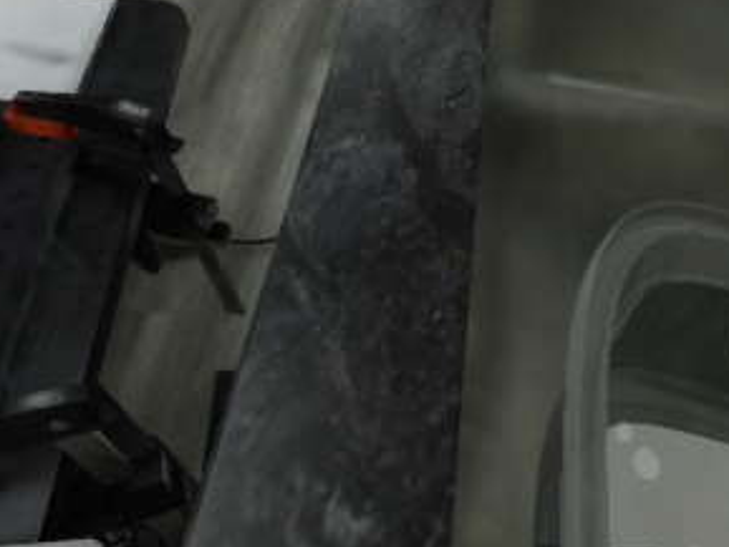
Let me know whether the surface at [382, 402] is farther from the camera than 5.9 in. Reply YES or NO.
YES
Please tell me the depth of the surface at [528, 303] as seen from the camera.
17.3 in
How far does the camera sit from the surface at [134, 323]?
52.7 in
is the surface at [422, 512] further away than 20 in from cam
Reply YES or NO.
NO
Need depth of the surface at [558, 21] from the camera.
20.7 in
